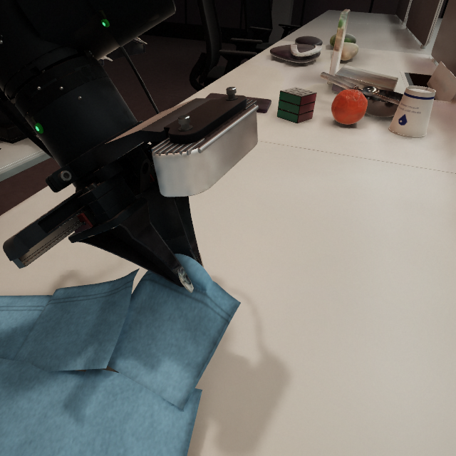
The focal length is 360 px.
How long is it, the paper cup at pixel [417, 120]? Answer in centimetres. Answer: 10.8 cm.
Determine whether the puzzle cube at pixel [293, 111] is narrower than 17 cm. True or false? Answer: True.
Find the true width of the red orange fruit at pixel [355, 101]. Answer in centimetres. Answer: 7.2 cm.
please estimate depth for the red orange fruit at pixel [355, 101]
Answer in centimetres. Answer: 75.2 cm.
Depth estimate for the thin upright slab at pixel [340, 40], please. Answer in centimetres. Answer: 103.3 cm.
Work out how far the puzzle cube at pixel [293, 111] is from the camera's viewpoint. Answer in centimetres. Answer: 78.6 cm.
